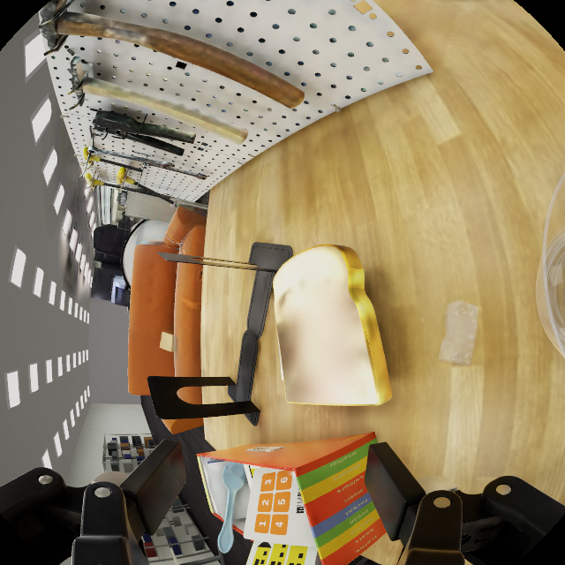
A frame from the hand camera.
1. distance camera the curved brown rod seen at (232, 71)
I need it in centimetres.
18.5 cm.
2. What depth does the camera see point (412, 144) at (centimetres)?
19.1 cm.
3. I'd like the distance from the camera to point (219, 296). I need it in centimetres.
51.9 cm.
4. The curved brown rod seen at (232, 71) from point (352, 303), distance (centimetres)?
24.7 cm.
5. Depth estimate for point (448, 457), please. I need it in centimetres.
13.2 cm.
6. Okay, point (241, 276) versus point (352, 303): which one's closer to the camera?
Point (352, 303).
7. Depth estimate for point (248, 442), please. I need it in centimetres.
36.8 cm.
